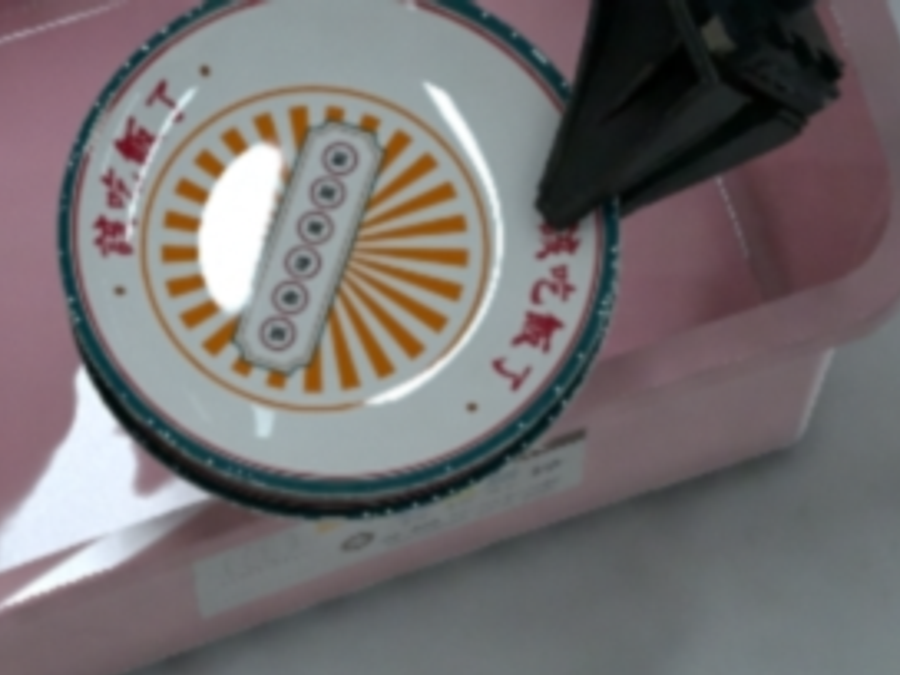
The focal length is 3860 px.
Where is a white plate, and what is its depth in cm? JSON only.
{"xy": [365, 243], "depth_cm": 123.3}
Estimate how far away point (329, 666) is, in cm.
140.8
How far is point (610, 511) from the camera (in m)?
1.431
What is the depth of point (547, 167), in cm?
122.7
